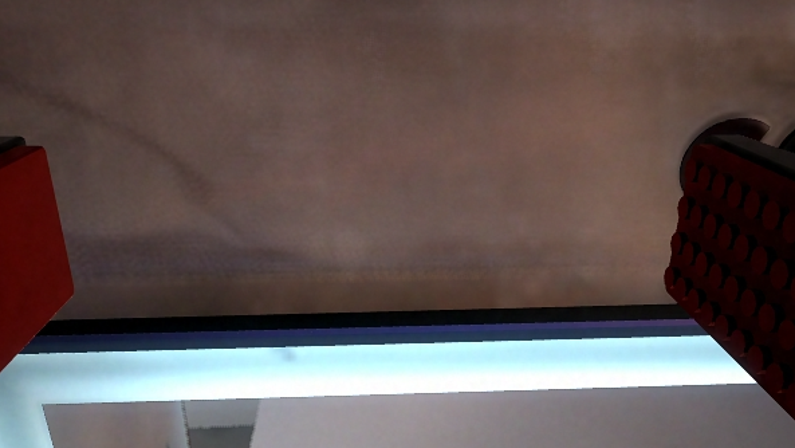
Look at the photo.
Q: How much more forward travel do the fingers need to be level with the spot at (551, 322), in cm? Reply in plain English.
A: Around 29.4 cm forward.
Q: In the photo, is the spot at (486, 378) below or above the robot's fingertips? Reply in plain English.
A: The spot at (486, 378) appears below the robot's fingertips in the photo.
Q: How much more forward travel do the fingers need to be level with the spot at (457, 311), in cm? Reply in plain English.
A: Around 31.2 cm forward.
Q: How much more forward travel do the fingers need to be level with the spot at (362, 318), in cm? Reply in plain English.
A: Around 30.4 cm forward.
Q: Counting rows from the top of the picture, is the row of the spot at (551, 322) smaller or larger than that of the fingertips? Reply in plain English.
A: The row number is larger for the spot at (551, 322).
